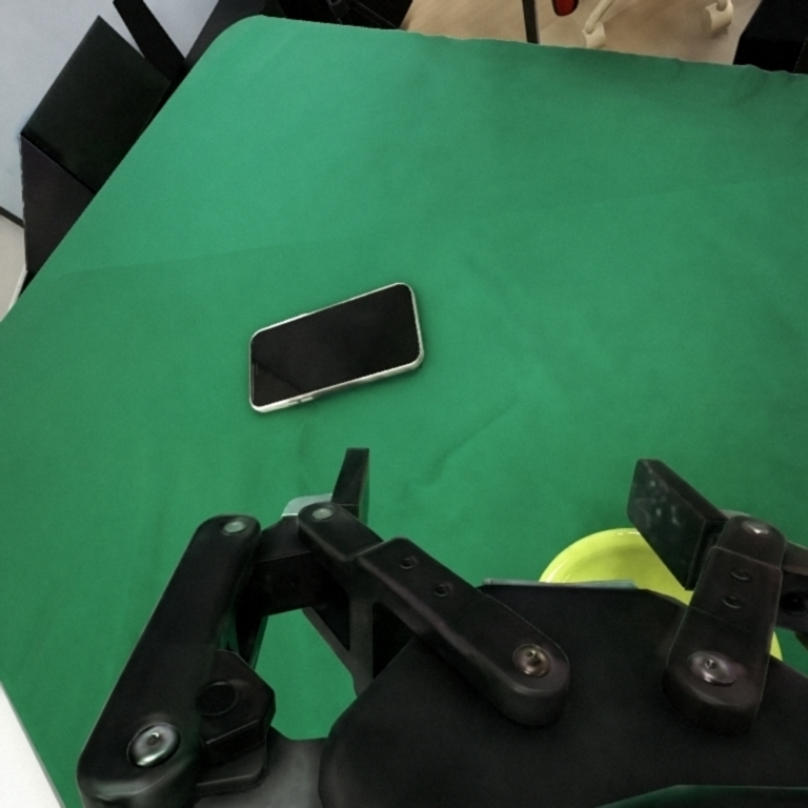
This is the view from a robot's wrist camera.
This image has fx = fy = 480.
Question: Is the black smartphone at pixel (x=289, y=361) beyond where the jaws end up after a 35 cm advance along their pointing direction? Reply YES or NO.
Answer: NO

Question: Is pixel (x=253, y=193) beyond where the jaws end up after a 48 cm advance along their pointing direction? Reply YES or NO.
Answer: NO

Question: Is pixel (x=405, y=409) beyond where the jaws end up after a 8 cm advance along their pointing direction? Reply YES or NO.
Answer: YES

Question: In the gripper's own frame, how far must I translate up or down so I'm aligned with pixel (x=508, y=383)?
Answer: 1.9 cm down

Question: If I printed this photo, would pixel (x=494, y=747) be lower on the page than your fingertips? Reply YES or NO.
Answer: YES

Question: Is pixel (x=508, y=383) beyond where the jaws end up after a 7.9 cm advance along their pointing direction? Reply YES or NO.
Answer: YES

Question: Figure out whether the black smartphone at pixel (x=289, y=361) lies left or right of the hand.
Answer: left

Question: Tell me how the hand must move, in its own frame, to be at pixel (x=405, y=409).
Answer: 3.1 cm left, 4.3 cm down, 17.3 cm forward

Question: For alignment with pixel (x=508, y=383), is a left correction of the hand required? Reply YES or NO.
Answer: NO

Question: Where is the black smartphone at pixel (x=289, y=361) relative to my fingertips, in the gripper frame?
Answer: 12.4 cm left, 2.0 cm down, 22.3 cm forward

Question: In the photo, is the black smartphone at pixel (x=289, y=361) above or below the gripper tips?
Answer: above

